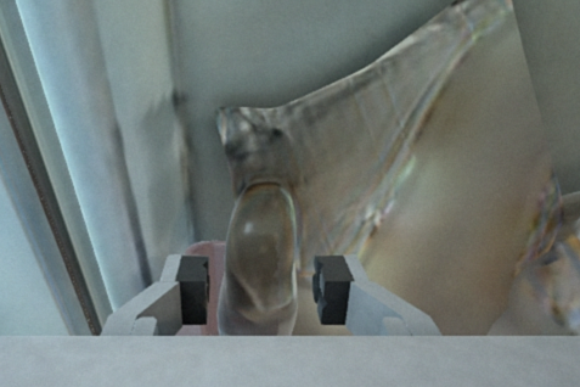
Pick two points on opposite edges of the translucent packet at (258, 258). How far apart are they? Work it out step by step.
Actual span ≈ 2.6 cm
Endpoints: (223, 258), (293, 258)
Span in pixels = 293 - 223 = 70 px
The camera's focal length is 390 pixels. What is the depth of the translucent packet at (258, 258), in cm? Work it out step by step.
Depth = focal length · actual span / span in pixels = 390 · 2.6 / 70 = 14.5 cm
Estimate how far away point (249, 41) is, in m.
0.16
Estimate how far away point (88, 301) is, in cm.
23.3
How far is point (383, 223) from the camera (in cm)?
15.7
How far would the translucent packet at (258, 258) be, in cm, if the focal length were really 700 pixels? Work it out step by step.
Depth = focal length · actual span / span in pixels = 700 · 2.6 / 70 = 26.0 cm
